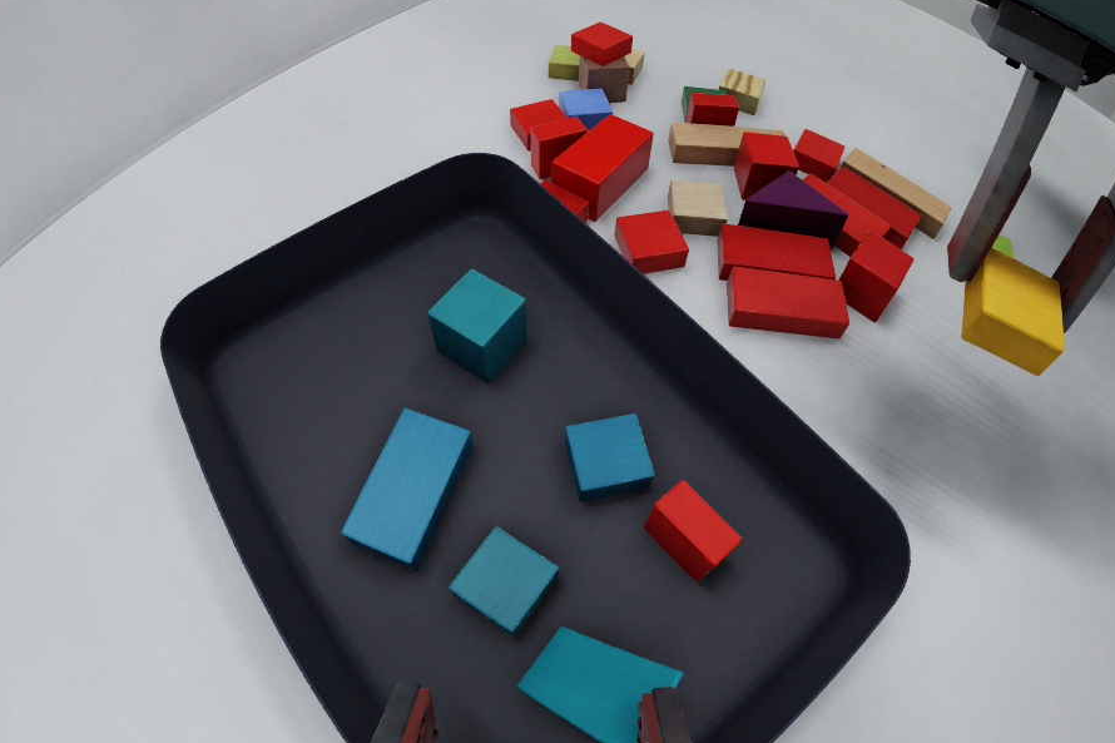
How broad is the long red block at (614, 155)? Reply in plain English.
Around 41 mm across.
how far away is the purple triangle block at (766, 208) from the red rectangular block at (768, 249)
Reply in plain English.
About 22 mm apart.
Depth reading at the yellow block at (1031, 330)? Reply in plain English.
That's 131 mm.
